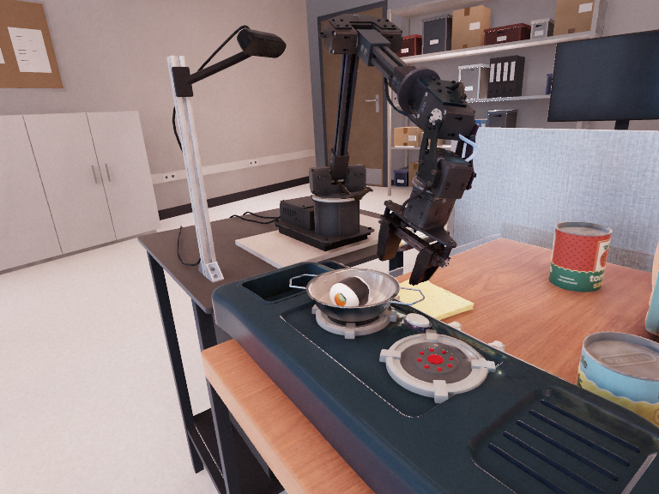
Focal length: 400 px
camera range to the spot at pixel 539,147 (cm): 77.1
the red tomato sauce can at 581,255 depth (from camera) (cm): 51.9
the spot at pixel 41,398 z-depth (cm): 149.0
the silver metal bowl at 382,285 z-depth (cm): 43.8
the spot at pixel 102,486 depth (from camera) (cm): 111.4
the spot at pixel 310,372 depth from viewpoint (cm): 32.8
